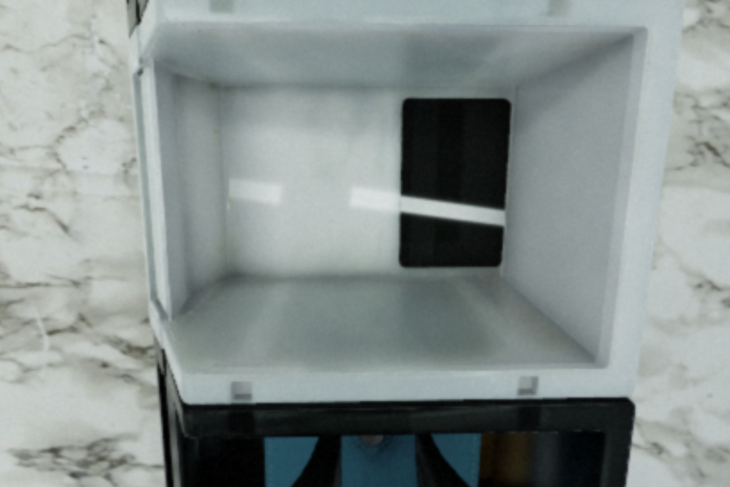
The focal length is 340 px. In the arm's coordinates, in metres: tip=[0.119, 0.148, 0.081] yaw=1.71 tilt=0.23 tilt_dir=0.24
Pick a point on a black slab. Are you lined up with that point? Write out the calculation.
Black slab: pixel (437, 163)
Where the gripper would land: (374, 430)
Gap right in the picture ≈ 0.032 m
Gap up in the picture ≈ 0.124 m
Picture right, in the arm's axes = (cos(yaw), sin(yaw)) = (cos(1.71), sin(1.71)) = (-0.139, 0.990)
Picture up, in the arm's axes = (-sin(yaw), cos(yaw)) = (-0.990, -0.139)
Move = gap right · picture right + gap up · picture up = 0.032 · (-0.139, 0.990) + 0.124 · (-0.990, -0.139) = (-0.127, 0.014) m
Goal = tip + move = (0.119, 0.148) + (-0.127, 0.014) = (-0.008, 0.162) m
Distance to move = √((-0.127)² + 0.014²) = 0.128 m
Lined up (within 0.02 m)? 0.128 ≥ 0.02, so no
